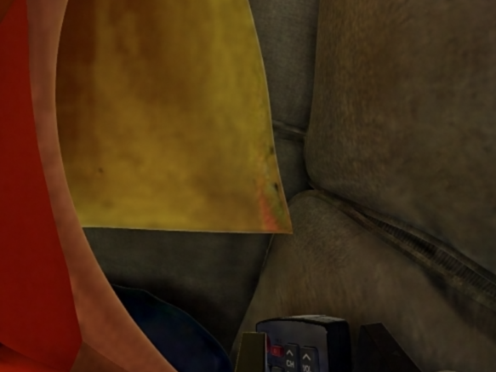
To reach pixel (259, 203), the hand has to go left.
To line the gripper up with pixel (123, 199), it should move 0.077 m left and 0.051 m up.
Centering the tool tip on pixel (213, 34) calls for a sideways translation of 0.036 m left.
Pixel (213, 34) lies ahead of the gripper tips, along the gripper axis, by 0.010 m.
In the gripper's forward direction, the gap from the tips to pixel (123, 199) measures 0.023 m.
